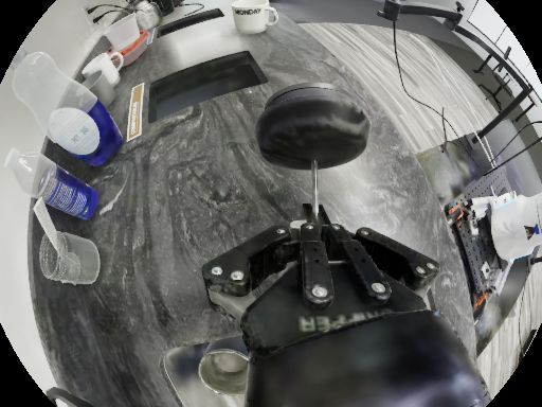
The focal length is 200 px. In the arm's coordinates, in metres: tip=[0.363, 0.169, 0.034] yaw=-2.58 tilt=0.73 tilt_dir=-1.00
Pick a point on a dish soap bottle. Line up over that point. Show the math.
Dish soap bottle: at (91, 144)
Going straight down, the gripper lands at: (299, 231)
Error right in the picture ≈ -0.336 m
Error up in the picture ≈ 0.108 m
Picture right, in the arm's axes = (cos(yaw), sin(yaw)) = (cos(-2.58), sin(-2.58)) = (-0.846, -0.533)
Picture up, in the arm's axes = (-sin(yaw), cos(yaw)) = (0.533, -0.846)
Move = error right × picture right + error up × picture up = -0.336 × (-0.846, -0.533) + 0.108 × (0.533, -0.846) = (0.342, 0.088) m
Target = tip + move = (0.363, 0.169) + (0.342, 0.088) = (0.705, 0.257) m
Length of the move = √(0.342² + 0.088²) = 0.353 m
Lined up already (within 0.02 m)? 0.353 ≥ 0.02, so no
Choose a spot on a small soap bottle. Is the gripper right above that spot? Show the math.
Small soap bottle: at (77, 198)
Going straight down, the gripper lands at: (299, 231)
Error right in the picture ≈ -0.327 m
Error up in the picture ≈ 0.014 m
Picture right, in the arm's axes = (cos(yaw), sin(yaw)) = (cos(-2.58), sin(-2.58)) = (-0.846, -0.533)
Picture up, in the arm's axes = (-sin(yaw), cos(yaw)) = (0.533, -0.846)
Move = error right × picture right + error up × picture up = -0.327 × (-0.846, -0.533) + 0.014 × (0.533, -0.846) = (0.284, 0.162) m
Target = tip + move = (0.363, 0.169) + (0.284, 0.162) = (0.647, 0.331) m
Length of the move = √(0.284² + 0.162²) = 0.327 m
Lined up (within 0.02 m)? 0.327 ≥ 0.02, so no
